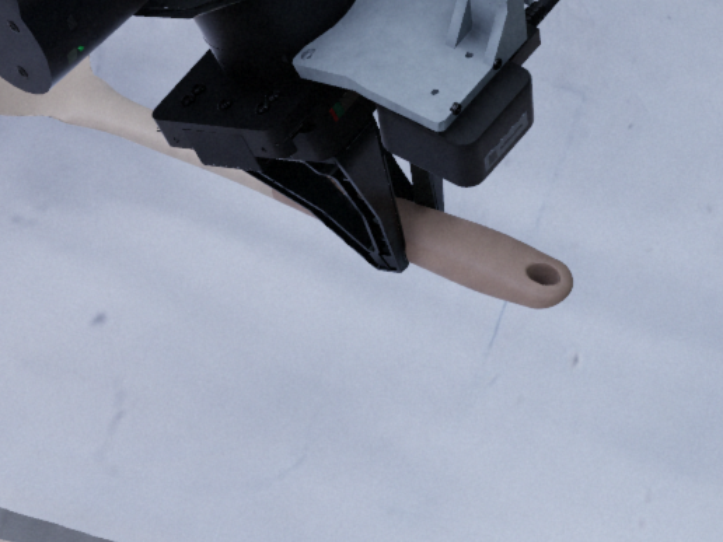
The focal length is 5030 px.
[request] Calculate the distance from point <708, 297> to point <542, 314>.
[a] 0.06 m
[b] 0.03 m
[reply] a
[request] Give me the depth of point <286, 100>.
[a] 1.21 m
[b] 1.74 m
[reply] b
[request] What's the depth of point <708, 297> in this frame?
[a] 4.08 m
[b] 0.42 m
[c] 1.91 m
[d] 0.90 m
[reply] c
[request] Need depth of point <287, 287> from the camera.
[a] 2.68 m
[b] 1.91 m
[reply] b
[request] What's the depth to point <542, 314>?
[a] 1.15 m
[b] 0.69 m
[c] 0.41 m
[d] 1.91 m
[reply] d
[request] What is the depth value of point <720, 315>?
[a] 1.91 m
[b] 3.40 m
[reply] a
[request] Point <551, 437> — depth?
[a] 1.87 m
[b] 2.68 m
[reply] a
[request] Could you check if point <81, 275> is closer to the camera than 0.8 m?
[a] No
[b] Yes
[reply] a
